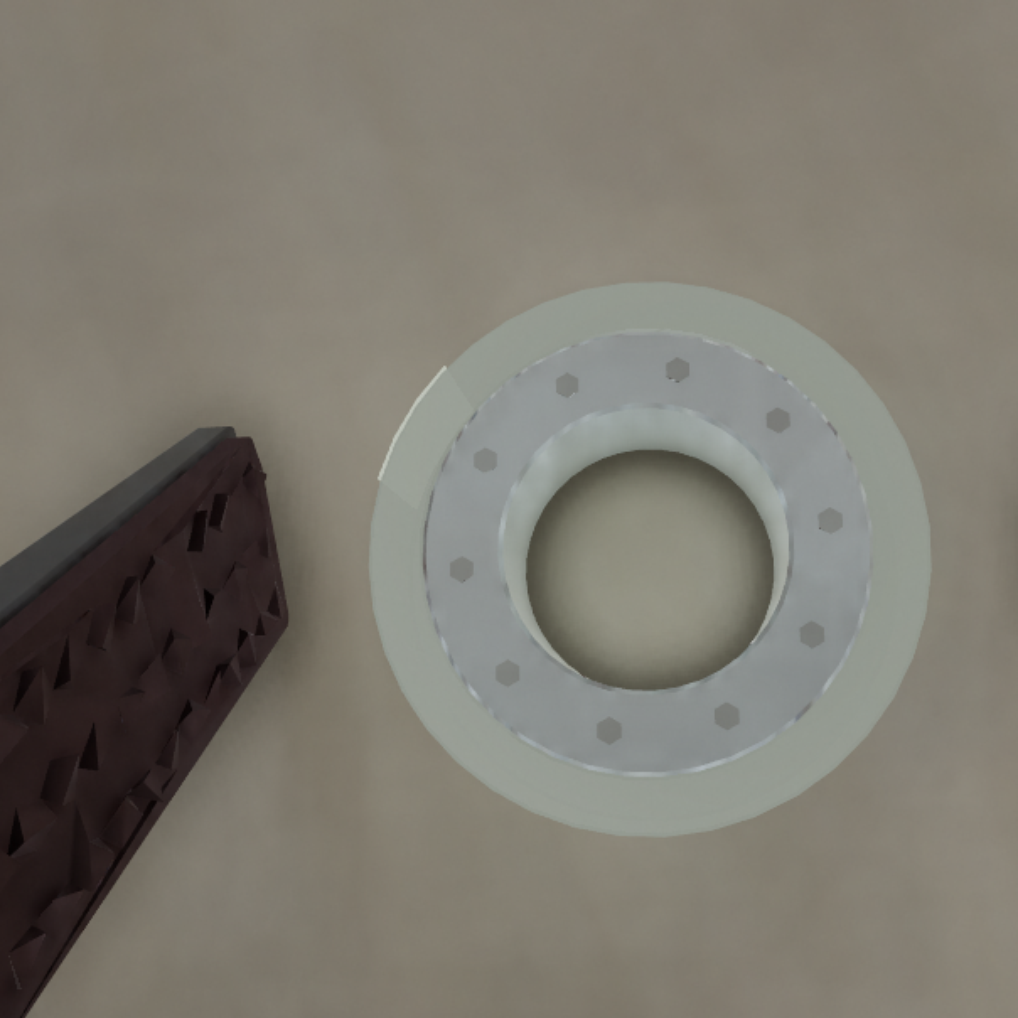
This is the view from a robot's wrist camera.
### What gripper opening do I need for the clear tape roll at (575, 373)? In mm, please.
50 millimeters

### Checking: how far is the clear tape roll at (575, 373) from my camera right now? In mm, please.
97 millimeters

